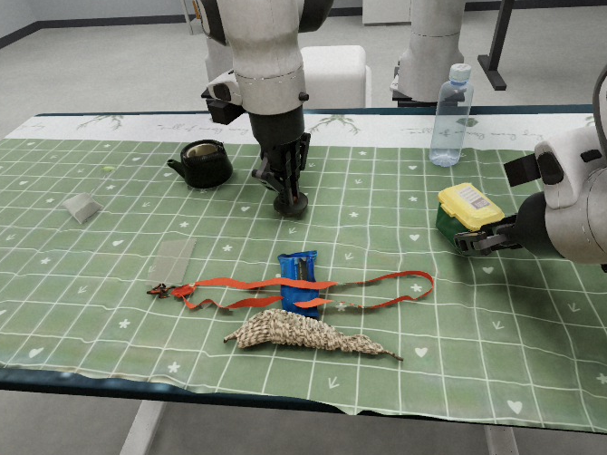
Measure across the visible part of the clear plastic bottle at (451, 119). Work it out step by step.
True span ≈ 15.1 cm
Edges: (443, 166), (458, 81)
Span in the image = √((458 − 443)² + (166 − 81)²) = 86 px
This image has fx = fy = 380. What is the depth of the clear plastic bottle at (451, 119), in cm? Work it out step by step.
Distance from the camera = focal length × true span / span in the image = 380 × 15.1 / 86 = 66.7 cm
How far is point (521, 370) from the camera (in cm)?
43.1
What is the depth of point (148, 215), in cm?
67.1
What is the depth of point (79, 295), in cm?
54.8
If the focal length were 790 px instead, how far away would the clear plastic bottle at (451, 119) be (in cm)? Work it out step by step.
Distance from the camera = focal length × true span / span in the image = 790 × 15.1 / 86 = 138.7 cm
